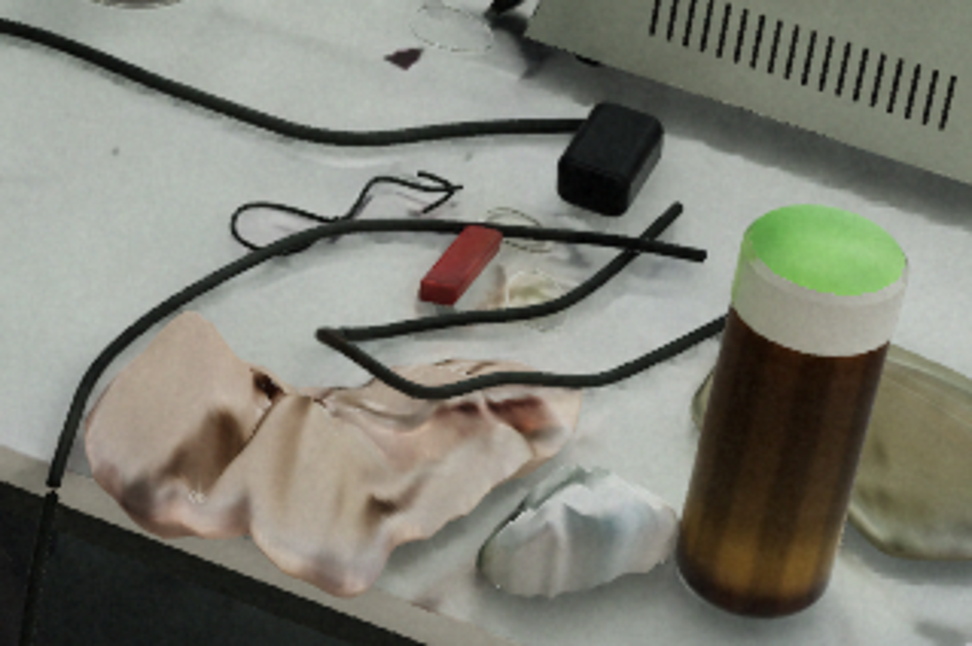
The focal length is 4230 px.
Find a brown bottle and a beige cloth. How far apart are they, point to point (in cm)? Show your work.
Brown bottle: pixel (799, 422), depth ≈ 185.6 cm
Beige cloth: pixel (233, 464), depth ≈ 195.8 cm
Difference in the image plane ≈ 24.6 cm
Depth difference = 195.8 − 185.6 = 10.2 cm
Straight-line distance = √(difference in the image plane² + depth difference²) = √(24.6² + 10.2²) = 26.6 cm
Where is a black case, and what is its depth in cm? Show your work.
Pixel: (607, 147)
Edges: (574, 137), (645, 182)
Size in pixels = √((645 − 574)² + (182 − 137)²) = 84 px
Real size ≈ 4.4 cm
Distance from the camera = focal length × real size ÷ size in pixels = 4230 × 4.4 ÷ 84 = 221.6 cm
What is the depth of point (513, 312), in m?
2.094
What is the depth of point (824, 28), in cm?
219.8
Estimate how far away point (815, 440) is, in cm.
186.3
